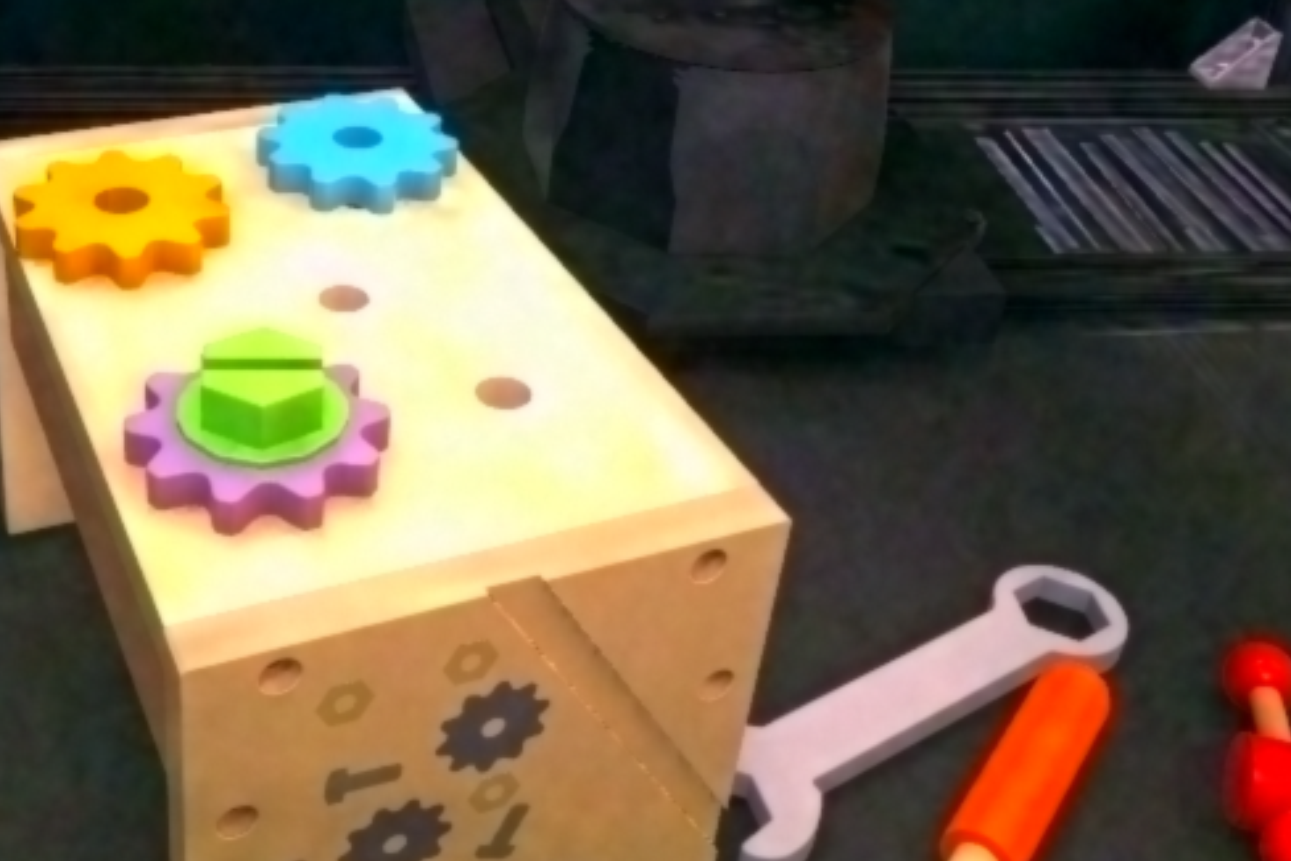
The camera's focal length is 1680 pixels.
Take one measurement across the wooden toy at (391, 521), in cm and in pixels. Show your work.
True span ≈ 13.4 cm
Opposite edges: (108, 614), (701, 421)
Apparent span = √((701 - 108)² + (614 - 421)²) = 624 px
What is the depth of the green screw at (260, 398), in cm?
34.6
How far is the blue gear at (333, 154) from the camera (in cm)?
44.5
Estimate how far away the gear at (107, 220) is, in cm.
40.2
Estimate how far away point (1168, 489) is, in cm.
55.7
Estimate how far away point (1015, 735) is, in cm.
43.5
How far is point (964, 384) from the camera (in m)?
0.605
